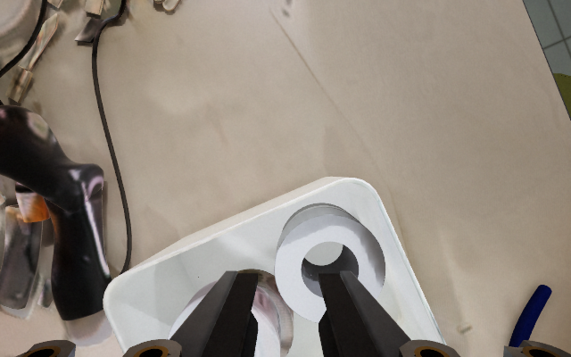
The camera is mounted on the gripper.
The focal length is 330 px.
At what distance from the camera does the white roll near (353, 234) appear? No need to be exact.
6 in.

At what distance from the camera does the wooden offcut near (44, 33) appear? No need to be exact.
8 in.

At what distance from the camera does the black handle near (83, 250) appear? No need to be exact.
8 in.

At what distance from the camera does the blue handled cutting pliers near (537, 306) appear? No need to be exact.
8 in.

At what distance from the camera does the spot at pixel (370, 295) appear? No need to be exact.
4 in.

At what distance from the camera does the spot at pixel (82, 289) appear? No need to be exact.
8 in.

